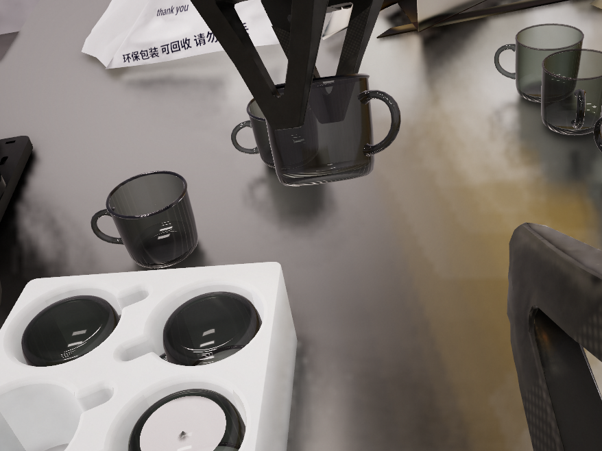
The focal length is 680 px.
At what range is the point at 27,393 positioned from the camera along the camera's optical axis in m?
0.324

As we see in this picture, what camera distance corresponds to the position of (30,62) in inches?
32.67

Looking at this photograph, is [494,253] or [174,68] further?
[174,68]

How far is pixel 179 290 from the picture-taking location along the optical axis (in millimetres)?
356

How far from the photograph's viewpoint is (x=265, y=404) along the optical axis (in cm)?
29.5

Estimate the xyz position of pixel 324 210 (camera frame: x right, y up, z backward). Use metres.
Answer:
(0.017, 0.011, -0.493)

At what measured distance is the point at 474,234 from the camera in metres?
0.446

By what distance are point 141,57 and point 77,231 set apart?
297 mm

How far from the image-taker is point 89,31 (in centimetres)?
89.1

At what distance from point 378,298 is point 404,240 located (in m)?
0.057

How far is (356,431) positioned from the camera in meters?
0.337

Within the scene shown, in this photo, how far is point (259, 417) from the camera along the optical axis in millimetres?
282

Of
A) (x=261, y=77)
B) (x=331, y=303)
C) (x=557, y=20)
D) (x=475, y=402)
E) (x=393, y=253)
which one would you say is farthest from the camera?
(x=557, y=20)

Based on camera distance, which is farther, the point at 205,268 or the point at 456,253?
the point at 456,253

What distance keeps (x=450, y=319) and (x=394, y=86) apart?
0.309 meters

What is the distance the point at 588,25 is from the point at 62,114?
0.543m

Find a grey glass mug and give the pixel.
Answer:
(337, 100)

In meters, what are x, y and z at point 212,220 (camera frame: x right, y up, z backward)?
(-0.065, 0.004, -0.504)
